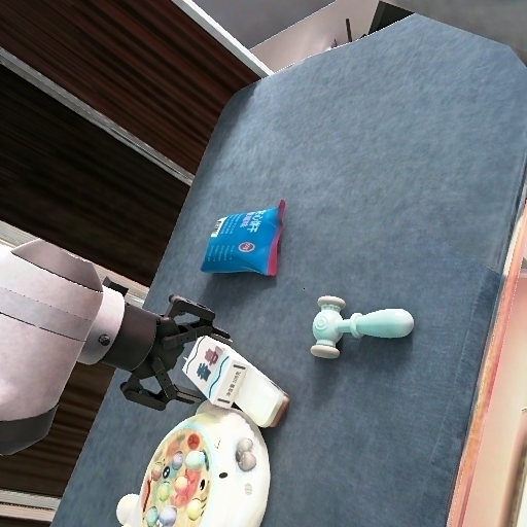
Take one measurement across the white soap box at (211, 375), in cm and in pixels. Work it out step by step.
Actual span: about 6.5 cm
Edges: (200, 390), (231, 351)
Span in pixels = sqrt((231 - 200)^2 + (390 - 351)^2) = 50 px
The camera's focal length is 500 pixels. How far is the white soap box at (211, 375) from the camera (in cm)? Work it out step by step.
Depth = focal length * actual span / span in pixels = 500 * 6.5 / 50 = 65.0 cm
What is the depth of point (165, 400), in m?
0.63
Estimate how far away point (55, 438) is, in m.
1.05
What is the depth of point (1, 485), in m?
1.02
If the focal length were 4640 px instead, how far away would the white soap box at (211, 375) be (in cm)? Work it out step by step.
Depth = focal length * actual span / span in pixels = 4640 * 6.5 / 50 = 603.2 cm
